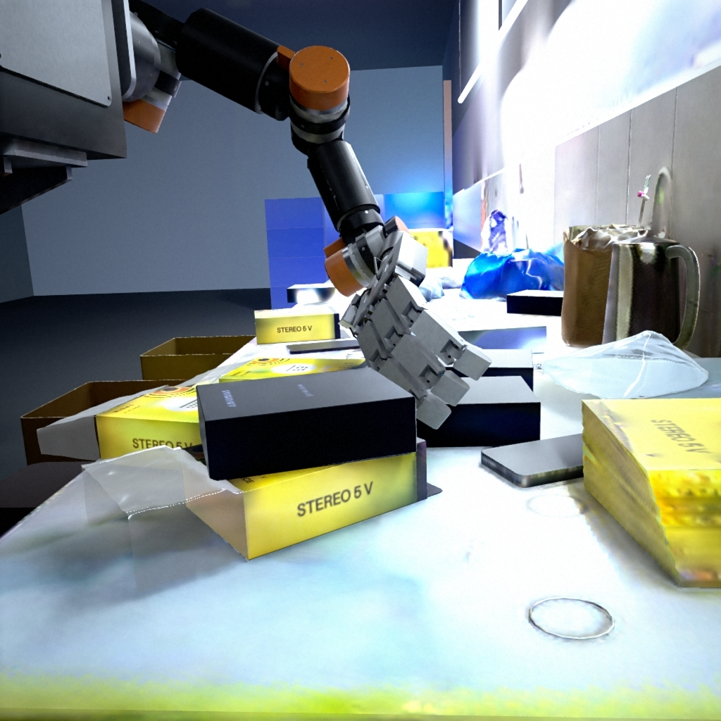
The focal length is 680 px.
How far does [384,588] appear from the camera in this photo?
46.9cm

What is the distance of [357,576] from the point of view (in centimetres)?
48.6

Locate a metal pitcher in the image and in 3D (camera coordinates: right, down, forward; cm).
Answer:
(632, 291), at (42.3, -10.7, 105.1)

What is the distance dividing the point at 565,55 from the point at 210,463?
2056 millimetres

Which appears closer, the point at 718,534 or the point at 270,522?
the point at 718,534

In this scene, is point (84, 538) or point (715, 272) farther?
point (715, 272)

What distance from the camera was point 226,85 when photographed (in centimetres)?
103.7

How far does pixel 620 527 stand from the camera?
1.783ft

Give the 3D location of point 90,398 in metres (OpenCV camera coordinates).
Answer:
(-0.855, 0.119, 2.142)

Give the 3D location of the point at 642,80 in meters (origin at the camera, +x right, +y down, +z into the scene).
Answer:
(0.596, -0.592, 1.430)

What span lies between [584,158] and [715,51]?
2.545ft

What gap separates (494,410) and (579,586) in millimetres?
288

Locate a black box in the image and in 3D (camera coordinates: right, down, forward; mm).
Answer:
[551, 303], at (464, -138, 1642)

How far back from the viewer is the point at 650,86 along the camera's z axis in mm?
1381

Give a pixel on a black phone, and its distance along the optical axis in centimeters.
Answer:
(543,453), 67.9 centimeters

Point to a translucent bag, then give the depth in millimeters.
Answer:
[624,360], 813 millimeters

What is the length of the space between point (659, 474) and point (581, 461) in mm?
186

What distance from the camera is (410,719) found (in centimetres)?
34.5

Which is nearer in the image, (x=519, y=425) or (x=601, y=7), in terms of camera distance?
(x=519, y=425)

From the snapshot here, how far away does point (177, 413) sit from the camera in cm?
71.8

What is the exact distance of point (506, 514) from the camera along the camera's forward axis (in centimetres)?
57.6
